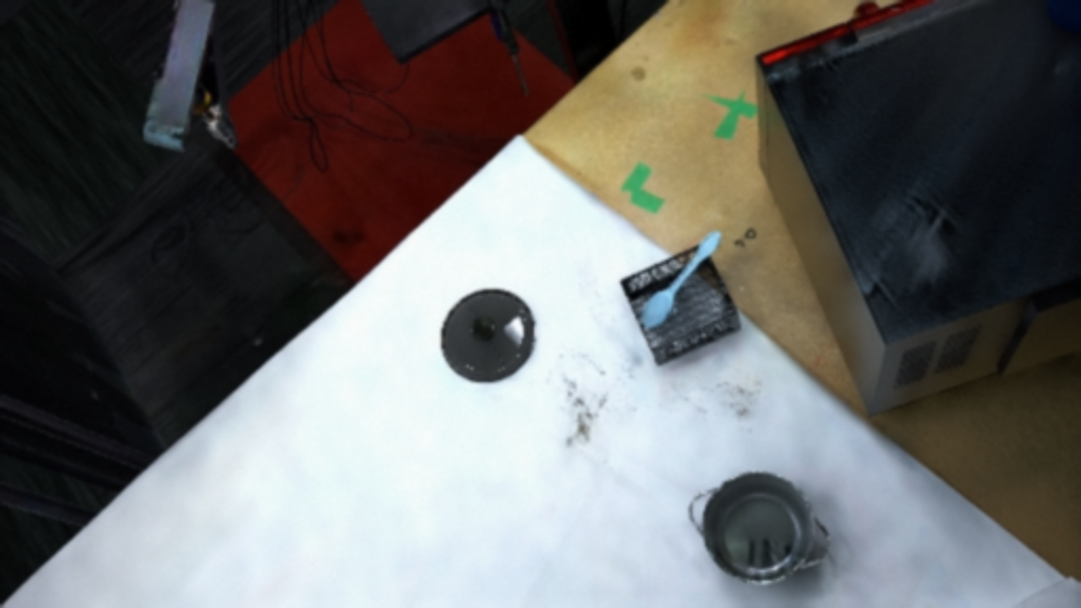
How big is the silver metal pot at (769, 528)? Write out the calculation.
Physical size ~ 12.3 cm
Edge pixels: (734, 476), (785, 578)
Apparent size = sqrt((785 - 734)**2 + (578 - 476)**2) = 114 px
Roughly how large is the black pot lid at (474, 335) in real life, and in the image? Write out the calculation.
Physical size ~ 12.0 cm
Edge pixels: (441, 335), (535, 335)
Apparent size = 535 - 441 = 94 px
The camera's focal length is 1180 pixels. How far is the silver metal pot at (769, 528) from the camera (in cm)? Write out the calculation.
Distance from the camera = focal length * physical size / apparent size = 1180 * 12.3 / 114 = 127.3 cm
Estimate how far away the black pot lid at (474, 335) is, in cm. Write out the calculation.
Distance from the camera = focal length * physical size / apparent size = 1180 * 12.0 / 94 = 150.6 cm
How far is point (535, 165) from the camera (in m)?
1.549
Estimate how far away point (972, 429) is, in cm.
133.3
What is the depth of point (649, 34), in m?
1.584
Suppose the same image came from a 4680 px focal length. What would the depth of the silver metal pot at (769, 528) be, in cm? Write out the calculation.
Distance from the camera = focal length * physical size / apparent size = 4680 * 12.3 / 114 = 504.9 cm
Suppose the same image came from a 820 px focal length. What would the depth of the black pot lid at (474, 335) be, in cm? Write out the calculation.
Distance from the camera = focal length * physical size / apparent size = 820 * 12.0 / 94 = 104.7 cm
